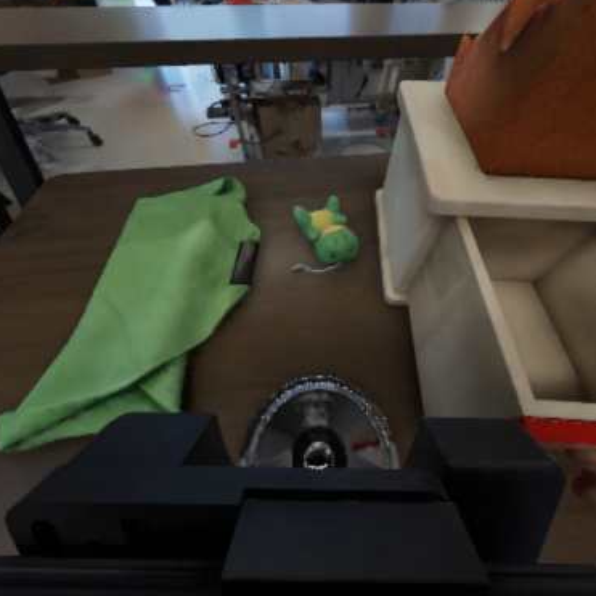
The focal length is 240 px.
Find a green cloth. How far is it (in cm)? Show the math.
Location: (185, 283)
Opposite edges: (74, 436), (239, 182)
Apparent size = sqrt((239 - 74)^2 + (436 - 182)^2) = 303 px
Actual size ≈ 24.8 cm
Depth = focal length * actual size / apparent size = 240 * 24.8 / 303 = 19.6 cm
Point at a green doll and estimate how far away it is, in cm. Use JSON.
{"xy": [325, 224], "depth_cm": 22.6}
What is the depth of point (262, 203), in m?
0.280
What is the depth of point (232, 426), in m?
0.158
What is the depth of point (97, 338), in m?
0.174
